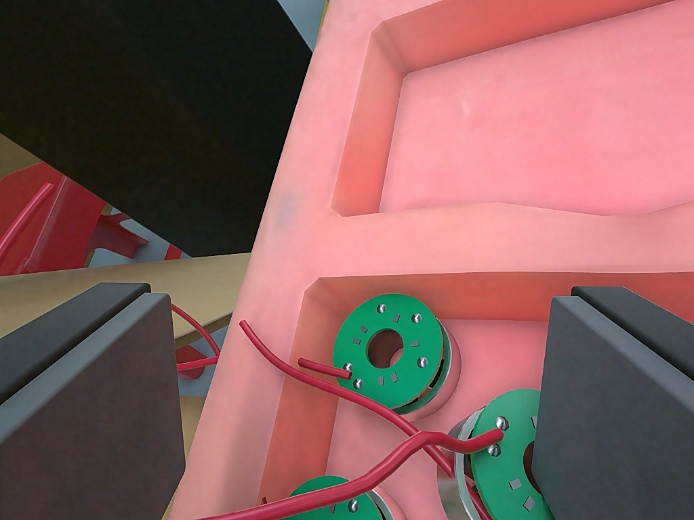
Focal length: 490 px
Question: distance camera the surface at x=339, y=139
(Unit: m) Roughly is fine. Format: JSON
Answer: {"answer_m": 0.12}

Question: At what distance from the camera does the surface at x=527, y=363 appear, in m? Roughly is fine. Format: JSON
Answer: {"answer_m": 0.09}

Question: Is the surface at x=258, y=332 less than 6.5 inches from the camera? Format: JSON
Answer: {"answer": true}

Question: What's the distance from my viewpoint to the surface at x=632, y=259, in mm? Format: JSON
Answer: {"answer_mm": 75}

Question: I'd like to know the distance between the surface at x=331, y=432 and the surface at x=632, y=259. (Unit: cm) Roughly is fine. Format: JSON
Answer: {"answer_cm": 7}

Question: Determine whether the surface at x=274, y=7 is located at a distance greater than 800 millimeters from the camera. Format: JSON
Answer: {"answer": false}

